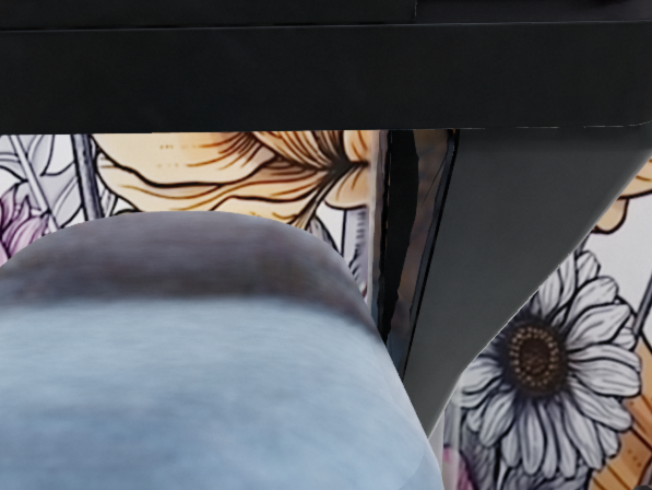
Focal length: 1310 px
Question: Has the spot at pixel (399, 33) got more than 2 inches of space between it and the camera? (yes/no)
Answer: yes

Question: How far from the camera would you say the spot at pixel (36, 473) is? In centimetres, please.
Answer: The depth is 9.4 centimetres.

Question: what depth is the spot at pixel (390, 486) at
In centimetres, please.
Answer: Close to 10.4 centimetres.

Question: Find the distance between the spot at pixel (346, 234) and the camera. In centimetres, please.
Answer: Approximately 67.3 centimetres.

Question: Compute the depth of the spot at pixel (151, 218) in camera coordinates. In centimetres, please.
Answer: Its depth is about 22.0 centimetres.

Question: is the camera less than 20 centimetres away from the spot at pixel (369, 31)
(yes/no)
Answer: yes

